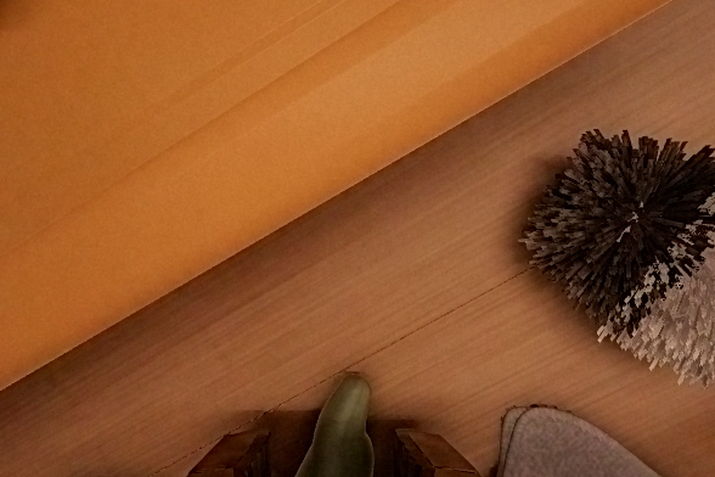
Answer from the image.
(1) How far is the spot at pixel (x=45, y=114) displaced sideways from the gripper fingers? Reply in plain English.
Solution: 109 millimetres to the left to line up with the spot at pixel (x=45, y=114).
(2) Measured only along the gripper's pointing direction, how far away from the fingertips is the spot at pixel (x=45, y=114)? Tell me briefly.
Solution: Approximately 14 millimetres.
